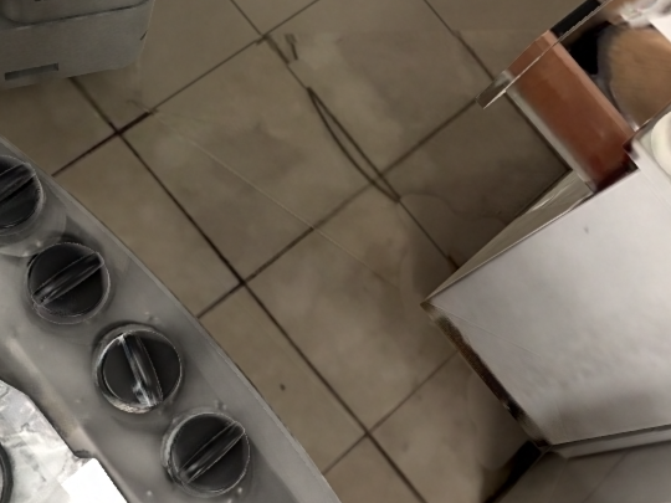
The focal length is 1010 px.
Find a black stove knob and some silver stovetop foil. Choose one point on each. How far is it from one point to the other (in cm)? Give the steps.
Black stove knob: at (138, 373), depth ~ 61.5 cm
Silver stovetop foil: at (91, 494), depth ~ 59.2 cm
Gap in the image plane ~ 7.1 cm
Depth gap = 61.5 - 59.2 = 2.3 cm
Straight-line distance = sqrt(gap in the image plane**2 + depth gap**2) = sqrt(7.1**2 + 2.3**2) = 7.5 cm
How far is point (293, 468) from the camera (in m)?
0.661
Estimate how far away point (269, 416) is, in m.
0.666
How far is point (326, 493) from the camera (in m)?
0.664
